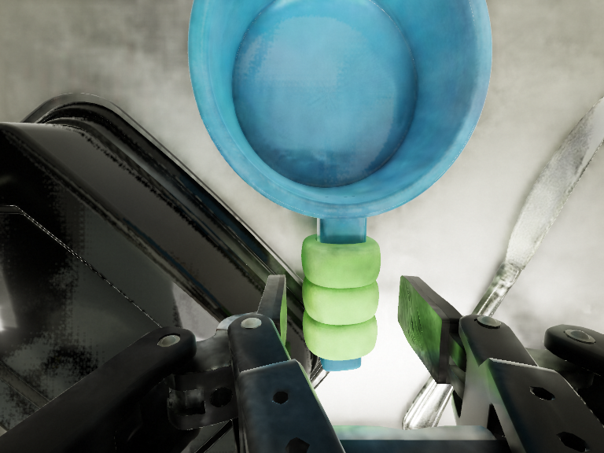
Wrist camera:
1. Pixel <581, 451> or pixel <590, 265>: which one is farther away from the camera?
pixel <590, 265>
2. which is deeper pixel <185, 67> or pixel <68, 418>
pixel <185, 67>
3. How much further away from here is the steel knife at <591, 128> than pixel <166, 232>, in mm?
about 22 mm
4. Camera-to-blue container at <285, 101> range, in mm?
about 146 mm
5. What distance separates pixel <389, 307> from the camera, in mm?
about 173 mm
